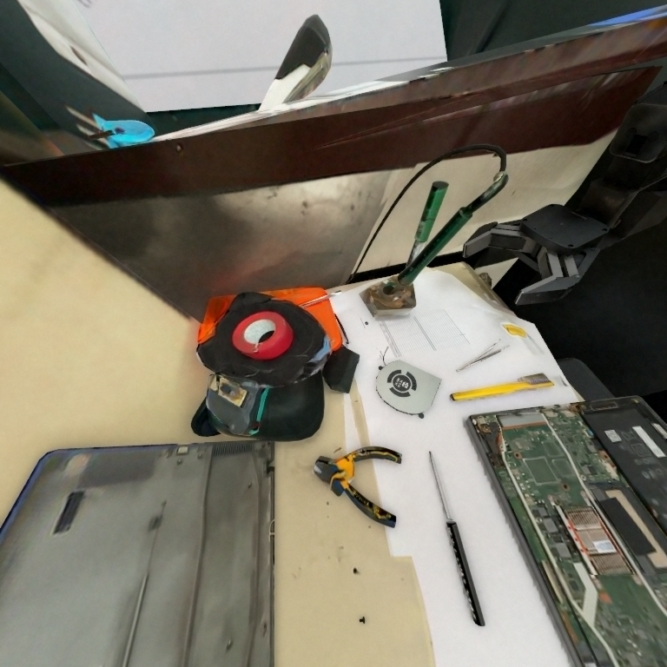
- the soldering iron holder @ (399, 300) range from camera: 369 millimeters
- distance from camera to the cooling fan @ (394, 386): 318 millimeters
- spatial distance the black bag @ (280, 423) to the cooling fan @ (394, 386): 183 millimeters
